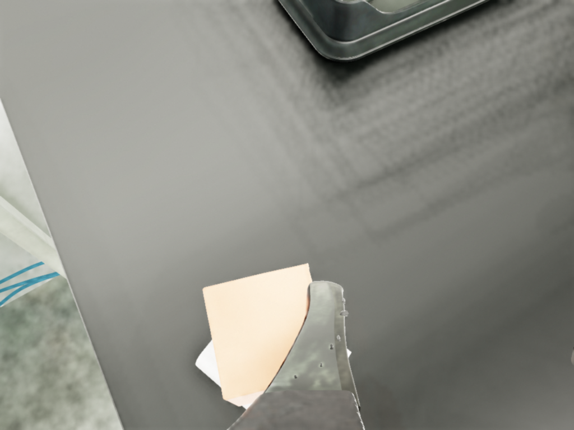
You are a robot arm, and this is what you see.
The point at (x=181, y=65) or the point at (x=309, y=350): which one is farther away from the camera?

point at (x=181, y=65)

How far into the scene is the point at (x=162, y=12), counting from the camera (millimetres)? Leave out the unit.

329

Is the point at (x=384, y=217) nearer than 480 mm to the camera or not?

Yes.

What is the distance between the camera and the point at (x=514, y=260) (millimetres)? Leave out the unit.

254

